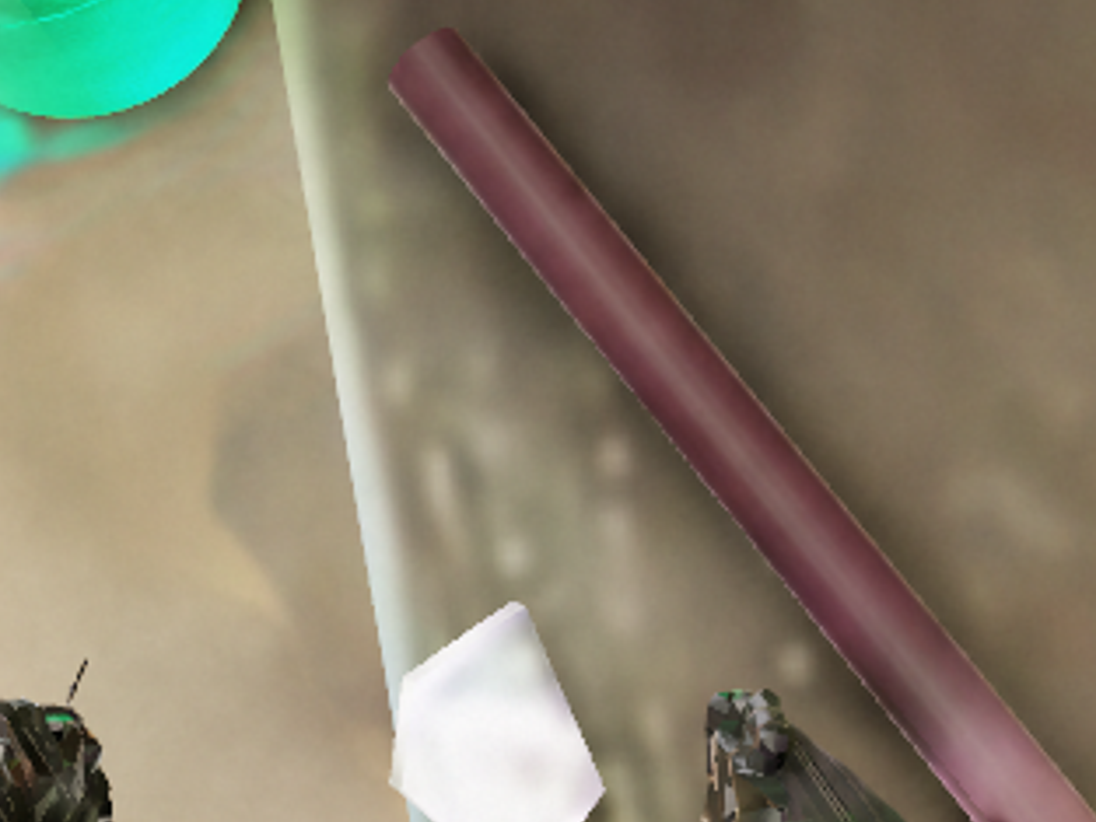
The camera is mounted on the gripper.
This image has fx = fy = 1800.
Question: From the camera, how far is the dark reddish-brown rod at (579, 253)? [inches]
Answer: 5.8 inches

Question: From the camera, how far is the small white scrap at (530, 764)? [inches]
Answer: 5.8 inches

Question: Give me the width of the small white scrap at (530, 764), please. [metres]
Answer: 0.018 metres

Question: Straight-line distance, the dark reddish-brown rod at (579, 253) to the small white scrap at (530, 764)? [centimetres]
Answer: 4.2 centimetres

